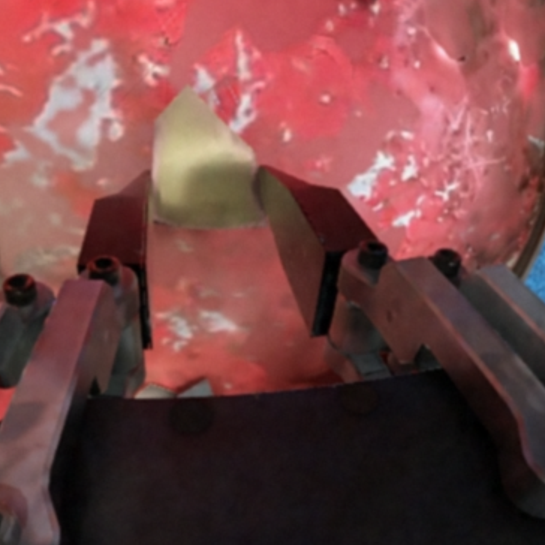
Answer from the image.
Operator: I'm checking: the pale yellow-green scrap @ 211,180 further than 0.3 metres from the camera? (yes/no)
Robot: no
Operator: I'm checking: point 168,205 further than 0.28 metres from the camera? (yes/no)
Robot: no
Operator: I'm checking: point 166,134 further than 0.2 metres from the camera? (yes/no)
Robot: no
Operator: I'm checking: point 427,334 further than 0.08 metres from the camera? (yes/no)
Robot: no
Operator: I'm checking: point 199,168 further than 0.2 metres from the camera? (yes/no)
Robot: no
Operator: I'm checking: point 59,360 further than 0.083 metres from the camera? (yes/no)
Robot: no
